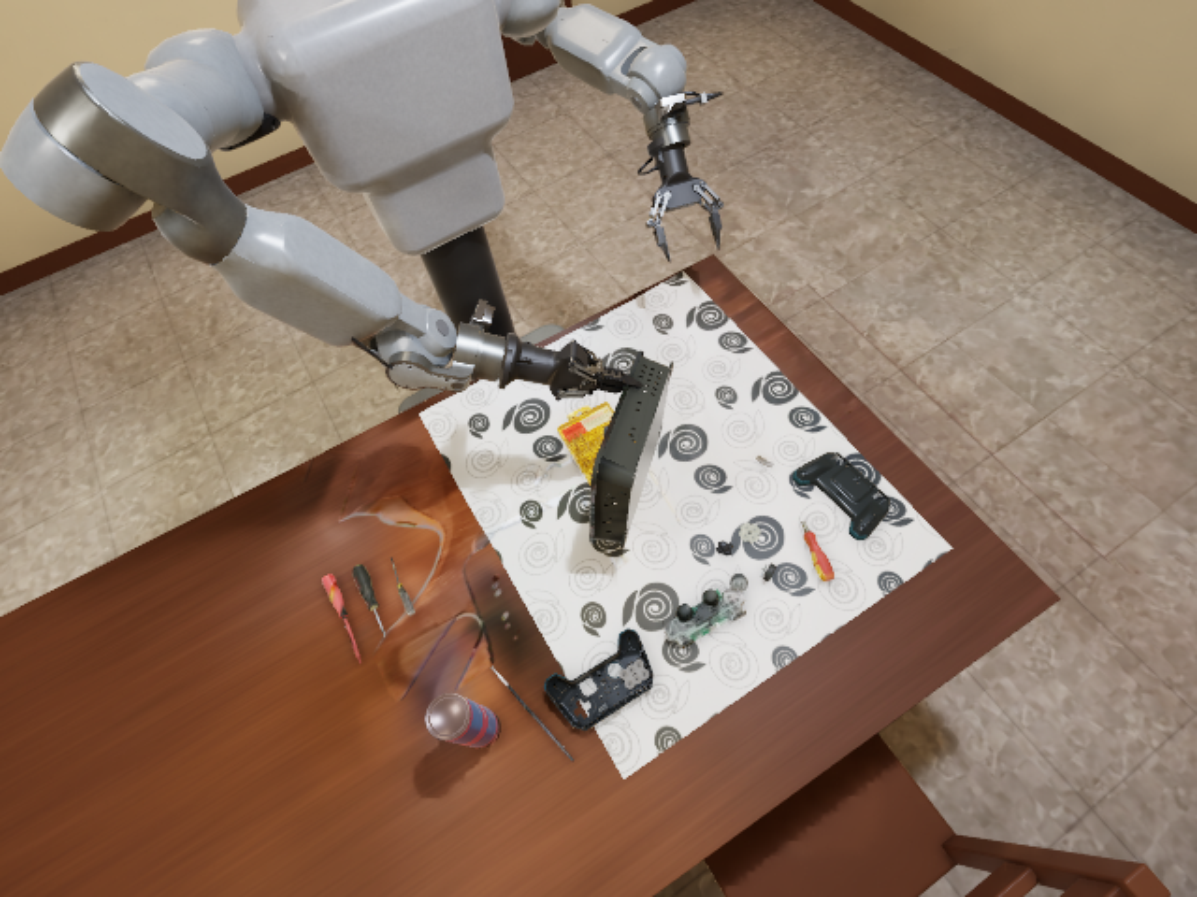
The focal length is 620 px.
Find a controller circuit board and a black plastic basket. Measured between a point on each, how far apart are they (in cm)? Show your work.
Controller circuit board: at (685, 621), depth: about 93.0 cm
Black plastic basket: at (640, 417), depth: about 84.8 cm
Difference across the image: about 31.0 cm
Depth difference = 93.0 - 84.8 = 8.2 cm
Distance = sqrt(difference across the image^2 + depth difference^2) = sqrt(31.0^2 + 8.2^2) = 32.1 cm
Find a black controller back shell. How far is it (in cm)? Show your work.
Pixel: (838, 486)
Edges: (811, 460), (878, 524)
Apparent size = sqrt((878 - 811)^2 + (524 - 460)^2) = 93 px
Actual size: about 14.4 cm
Distance from the camera = focal length * actual size / apparent size = 620 * 14.4 / 93 = 96.0 cm
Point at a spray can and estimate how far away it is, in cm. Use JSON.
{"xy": [457, 720], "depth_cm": 74.1}
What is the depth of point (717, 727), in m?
0.872
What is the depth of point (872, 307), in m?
2.199
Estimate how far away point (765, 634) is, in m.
0.927
